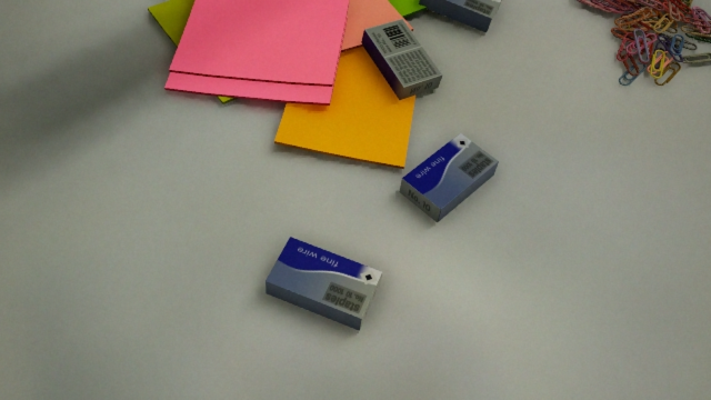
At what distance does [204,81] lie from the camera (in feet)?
1.47

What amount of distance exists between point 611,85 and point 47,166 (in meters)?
0.35

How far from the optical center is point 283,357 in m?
0.35

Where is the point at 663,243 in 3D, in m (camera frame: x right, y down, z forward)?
(0.171, 0.024, 0.409)

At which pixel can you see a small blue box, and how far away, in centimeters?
[341, 289], 36.0 centimeters

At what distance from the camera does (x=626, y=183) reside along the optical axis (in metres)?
0.43

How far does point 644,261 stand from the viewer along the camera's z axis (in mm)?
400

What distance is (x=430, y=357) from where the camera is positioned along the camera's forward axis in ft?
1.17

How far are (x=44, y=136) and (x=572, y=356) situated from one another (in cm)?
31.2

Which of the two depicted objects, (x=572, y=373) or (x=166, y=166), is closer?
(x=572, y=373)

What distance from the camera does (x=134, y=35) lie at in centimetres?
47.7

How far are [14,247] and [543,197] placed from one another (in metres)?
0.29

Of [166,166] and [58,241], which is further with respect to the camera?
[166,166]

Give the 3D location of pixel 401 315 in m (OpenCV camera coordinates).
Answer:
(0.023, 0.058, 0.369)

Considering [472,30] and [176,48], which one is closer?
[176,48]

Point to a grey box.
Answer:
(397, 56)

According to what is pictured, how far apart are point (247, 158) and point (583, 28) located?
0.854ft

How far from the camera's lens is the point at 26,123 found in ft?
1.39

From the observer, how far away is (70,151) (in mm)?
415
